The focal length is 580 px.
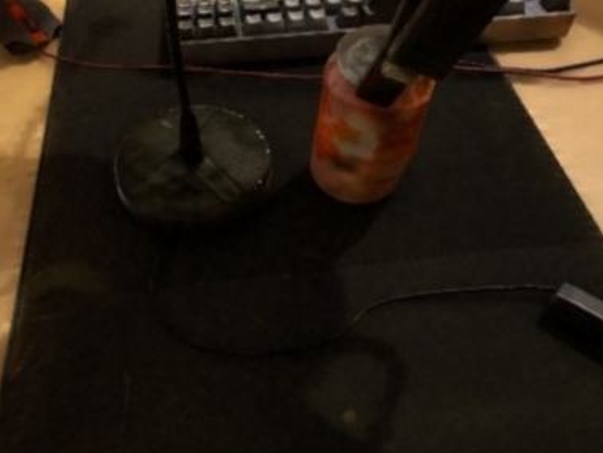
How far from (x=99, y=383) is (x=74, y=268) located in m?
0.090

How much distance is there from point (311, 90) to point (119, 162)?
0.187 m

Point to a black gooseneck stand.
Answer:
(199,148)

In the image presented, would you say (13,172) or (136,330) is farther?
(13,172)

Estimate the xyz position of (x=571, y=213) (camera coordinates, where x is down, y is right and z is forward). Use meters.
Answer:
(-0.010, 0.181, 0.453)

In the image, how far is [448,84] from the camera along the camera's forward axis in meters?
0.530

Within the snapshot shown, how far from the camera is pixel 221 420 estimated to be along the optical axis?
33.2cm

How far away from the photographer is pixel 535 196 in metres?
0.460

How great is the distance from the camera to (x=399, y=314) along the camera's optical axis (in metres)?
0.390

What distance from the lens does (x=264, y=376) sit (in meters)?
0.353

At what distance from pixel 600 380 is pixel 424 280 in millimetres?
106

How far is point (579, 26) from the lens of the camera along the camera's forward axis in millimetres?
595

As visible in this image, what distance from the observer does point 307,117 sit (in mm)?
494

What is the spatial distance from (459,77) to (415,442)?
12.94 inches

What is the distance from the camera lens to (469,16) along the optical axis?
26.1 cm

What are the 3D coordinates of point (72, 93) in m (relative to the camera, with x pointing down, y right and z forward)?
(-0.122, -0.210, 0.494)

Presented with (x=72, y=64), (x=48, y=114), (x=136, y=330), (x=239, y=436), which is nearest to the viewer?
(x=239, y=436)

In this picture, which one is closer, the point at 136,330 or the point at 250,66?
the point at 136,330
